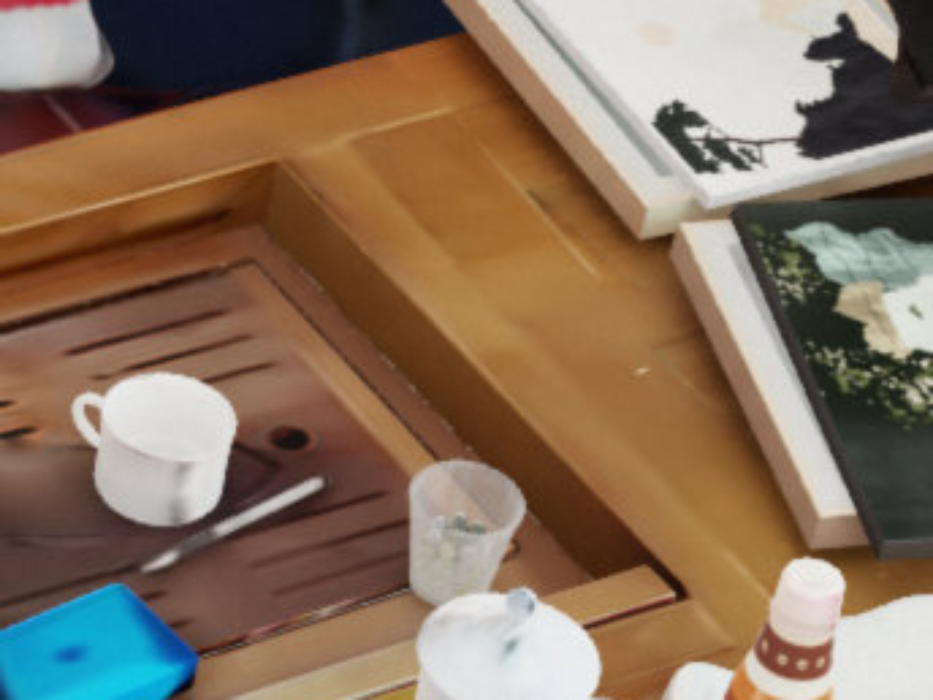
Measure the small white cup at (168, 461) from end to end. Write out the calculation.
Real size ~ 9.1 cm
Endpoints: (140, 374), (189, 523)
Size in pixels = sqrt((189 - 140)**2 + (523 - 374)**2) = 157 px
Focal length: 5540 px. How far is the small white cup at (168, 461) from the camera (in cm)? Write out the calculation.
Distance from the camera = focal length * real size / size in pixels = 5540 * 9.1 / 157 = 321.1 cm
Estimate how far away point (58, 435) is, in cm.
320.2
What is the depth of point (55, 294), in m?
3.306
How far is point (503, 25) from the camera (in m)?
3.423
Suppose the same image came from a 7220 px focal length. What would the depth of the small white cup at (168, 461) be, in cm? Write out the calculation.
Distance from the camera = focal length * real size / size in pixels = 7220 * 9.1 / 157 = 418.5 cm
